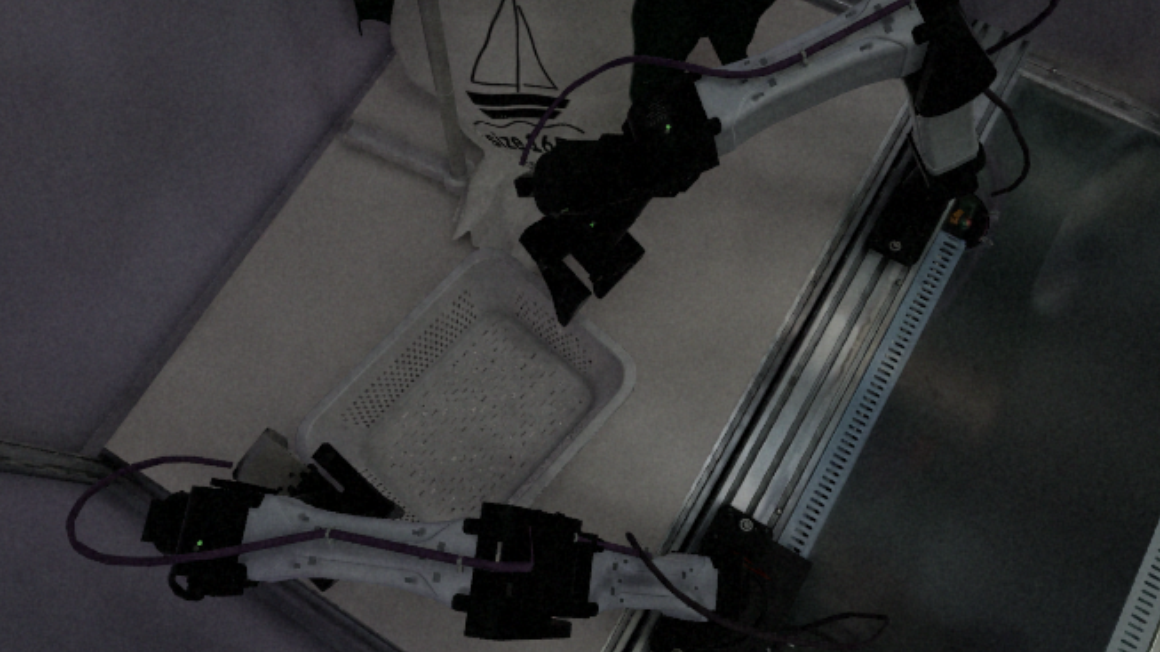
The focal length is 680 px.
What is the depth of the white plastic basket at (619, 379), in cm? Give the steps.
Actual size ≈ 26.8 cm
Edges: (387, 335), (550, 484)
Size in the image = √((550 - 387)² + (484 - 335)²) = 221 px
Depth = focal length · actual size / size in the image = 680 · 26.8 / 221 = 82.5 cm
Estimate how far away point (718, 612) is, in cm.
67.3
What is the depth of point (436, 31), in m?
0.726
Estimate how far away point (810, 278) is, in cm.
94.6
